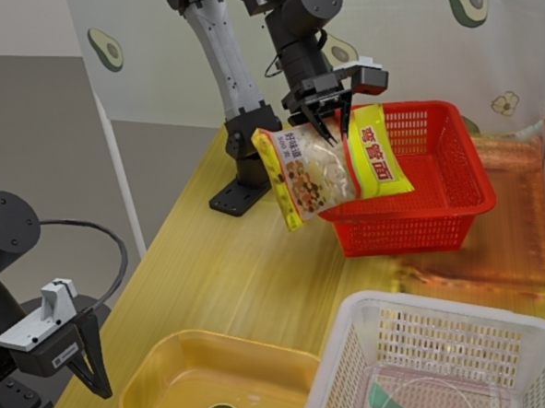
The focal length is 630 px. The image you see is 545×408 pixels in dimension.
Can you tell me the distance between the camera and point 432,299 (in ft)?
2.438

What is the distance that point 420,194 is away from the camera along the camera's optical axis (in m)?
1.067

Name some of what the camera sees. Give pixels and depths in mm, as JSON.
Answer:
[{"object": "white plastic basket", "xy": [544, 345], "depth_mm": 696}, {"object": "yellow pasta bag", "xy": [349, 172], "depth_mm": 809}, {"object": "red plastic basket", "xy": [362, 218], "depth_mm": 877}]

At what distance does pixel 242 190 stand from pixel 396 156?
11.42 inches

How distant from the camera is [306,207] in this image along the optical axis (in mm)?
813

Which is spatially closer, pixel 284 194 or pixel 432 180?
pixel 284 194

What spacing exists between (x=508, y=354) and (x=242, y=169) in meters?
0.557

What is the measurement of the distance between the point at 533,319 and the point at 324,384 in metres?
0.250

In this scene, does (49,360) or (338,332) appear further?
(338,332)

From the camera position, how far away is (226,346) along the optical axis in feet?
2.592

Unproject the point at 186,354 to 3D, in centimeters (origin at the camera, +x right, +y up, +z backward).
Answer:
(-10.9, -19.2, -81.3)

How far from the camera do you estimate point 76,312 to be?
1.743 feet

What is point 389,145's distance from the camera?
2.768ft

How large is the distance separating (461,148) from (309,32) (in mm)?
363

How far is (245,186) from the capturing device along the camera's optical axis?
3.709ft

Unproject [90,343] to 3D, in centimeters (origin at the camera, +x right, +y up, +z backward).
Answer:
(-17.0, -13.1, -59.9)

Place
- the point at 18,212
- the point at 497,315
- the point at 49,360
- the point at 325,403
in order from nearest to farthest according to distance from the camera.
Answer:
the point at 49,360, the point at 18,212, the point at 325,403, the point at 497,315

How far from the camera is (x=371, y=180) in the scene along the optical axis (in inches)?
32.42
